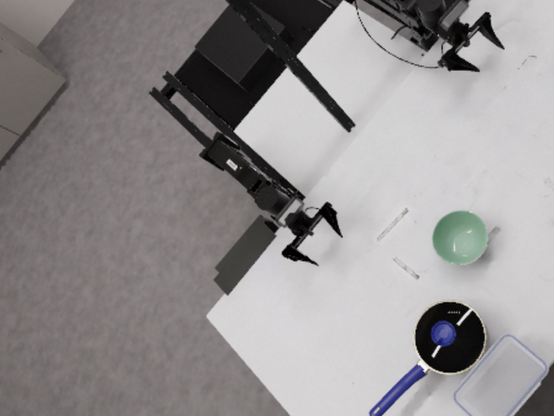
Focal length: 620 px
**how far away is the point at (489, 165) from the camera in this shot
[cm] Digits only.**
148

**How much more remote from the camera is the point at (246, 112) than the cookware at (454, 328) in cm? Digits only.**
76

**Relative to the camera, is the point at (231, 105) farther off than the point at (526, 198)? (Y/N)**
Y

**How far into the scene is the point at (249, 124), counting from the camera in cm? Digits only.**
195

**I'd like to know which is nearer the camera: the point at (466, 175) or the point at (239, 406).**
point at (466, 175)

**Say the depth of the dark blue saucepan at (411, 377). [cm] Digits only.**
132

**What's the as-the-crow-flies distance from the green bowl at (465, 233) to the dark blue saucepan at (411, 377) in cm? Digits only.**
37

